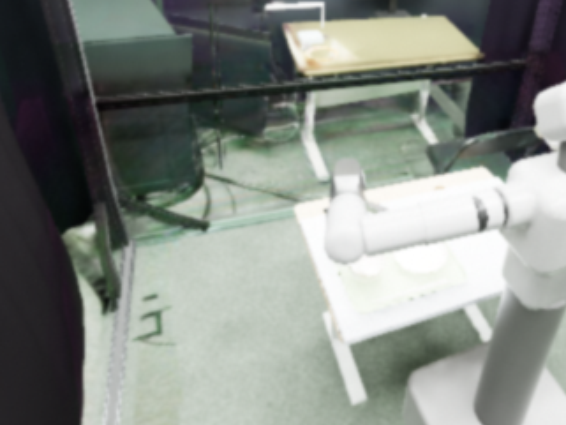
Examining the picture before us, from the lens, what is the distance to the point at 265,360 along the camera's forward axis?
2.258m

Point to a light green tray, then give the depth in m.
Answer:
[450,270], 1.655 m

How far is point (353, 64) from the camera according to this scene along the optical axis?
2.539 m

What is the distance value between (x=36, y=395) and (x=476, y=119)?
7.452 feet

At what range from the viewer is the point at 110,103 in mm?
2307

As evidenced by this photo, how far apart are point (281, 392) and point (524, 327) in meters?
1.075

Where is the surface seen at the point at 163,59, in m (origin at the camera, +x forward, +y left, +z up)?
(2.492, 0.497, 0.693)

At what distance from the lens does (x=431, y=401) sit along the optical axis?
174.9cm

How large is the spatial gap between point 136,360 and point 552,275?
1657mm

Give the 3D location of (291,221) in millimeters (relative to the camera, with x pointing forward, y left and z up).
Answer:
(2821, -75, -28)

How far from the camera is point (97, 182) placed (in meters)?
2.492

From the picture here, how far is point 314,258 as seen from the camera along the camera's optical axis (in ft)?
5.736

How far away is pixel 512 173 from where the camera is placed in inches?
43.68

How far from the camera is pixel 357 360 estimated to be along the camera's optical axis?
2203 millimetres

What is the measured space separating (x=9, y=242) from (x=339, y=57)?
154.8cm
